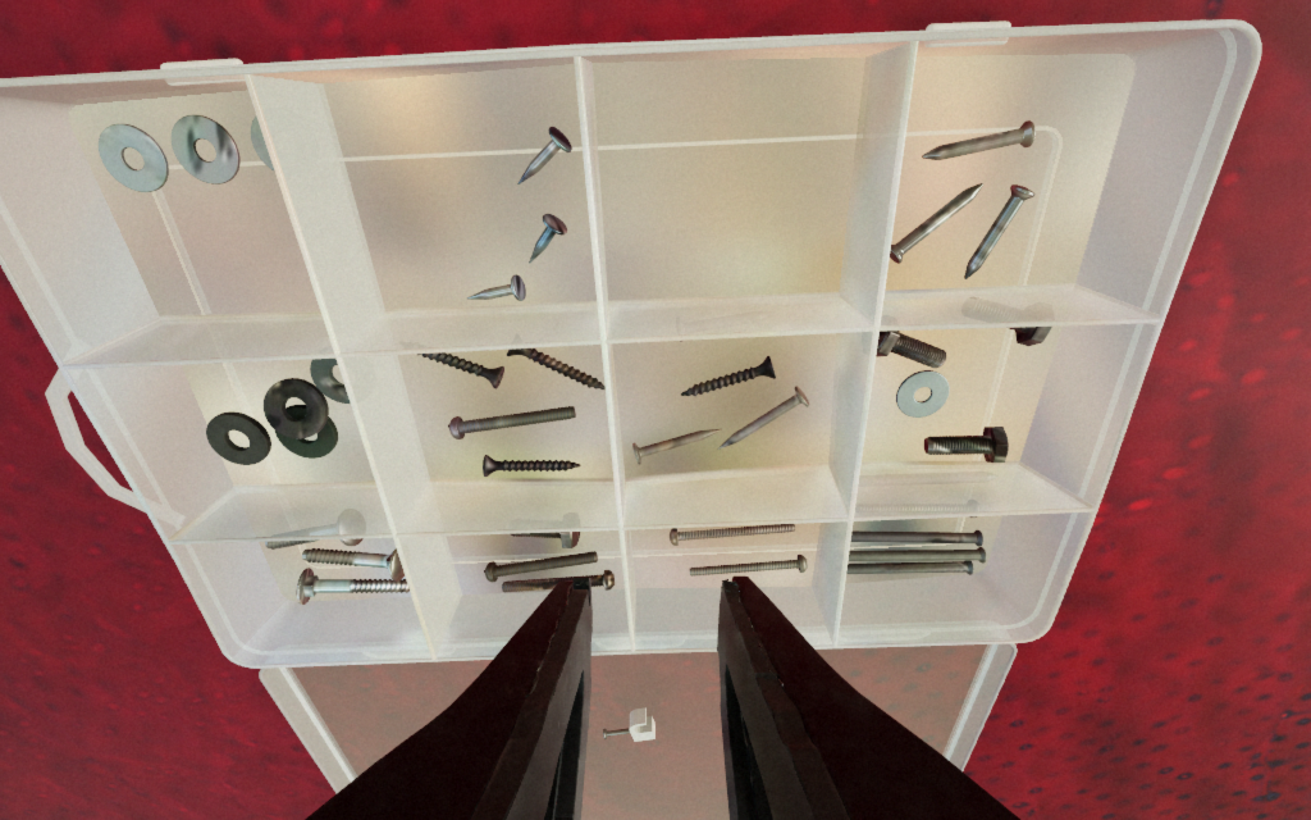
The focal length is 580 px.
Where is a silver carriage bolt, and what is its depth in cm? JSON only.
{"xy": [364, 560], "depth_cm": 17.7}
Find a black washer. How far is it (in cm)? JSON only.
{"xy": [223, 419], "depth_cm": 15.8}
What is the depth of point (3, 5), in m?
0.12
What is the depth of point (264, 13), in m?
0.12
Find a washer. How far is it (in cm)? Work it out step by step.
Position in the image: (940, 385)
Endpoints: (904, 413), (942, 374)
Size in pixels = √((942 - 904)² + (413 - 374)²) = 54 px
Actual size ≈ 1.4 cm
Depth = focal length × actual size / size in pixels = 580 × 1.4 / 54 = 15.0 cm
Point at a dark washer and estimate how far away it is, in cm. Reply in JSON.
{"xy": [325, 442], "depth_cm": 16.2}
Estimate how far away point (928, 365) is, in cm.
15.0
